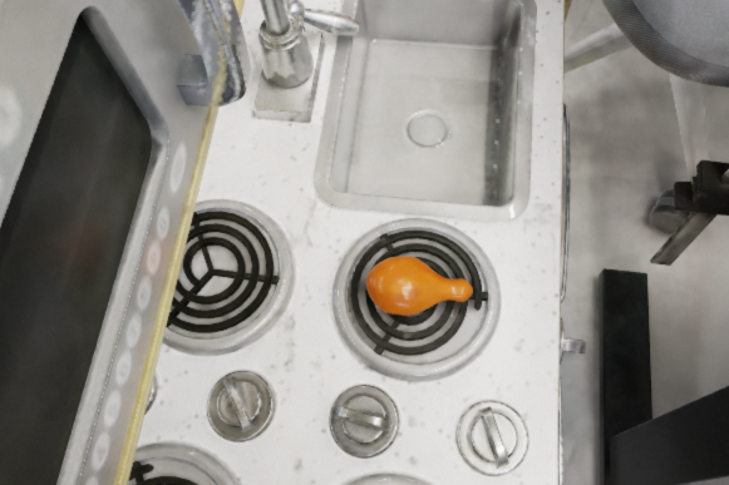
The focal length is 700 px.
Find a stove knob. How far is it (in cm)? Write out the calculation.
Location: (497, 430)
Edges: (472, 424), (514, 449)
Apparent size = √((514 - 472)² + (449 - 424)²) = 49 px
Actual size ≈ 3.3 cm
Depth = focal length × actual size / apparent size = 700 × 3.3 / 49 = 47.1 cm
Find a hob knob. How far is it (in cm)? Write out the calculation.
Location: (367, 415)
Edges: (353, 398), (375, 441)
Apparent size = √((375 - 353)² + (441 - 398)²) = 48 px
Actual size ≈ 3.4 cm
Depth = focal length × actual size / apparent size = 700 × 3.4 / 48 = 49.6 cm
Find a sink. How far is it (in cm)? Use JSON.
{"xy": [433, 65], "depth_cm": 73.9}
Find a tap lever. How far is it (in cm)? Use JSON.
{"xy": [326, 23], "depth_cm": 64.1}
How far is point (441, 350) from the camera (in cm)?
54.1
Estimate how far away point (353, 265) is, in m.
0.571
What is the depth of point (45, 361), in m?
0.244
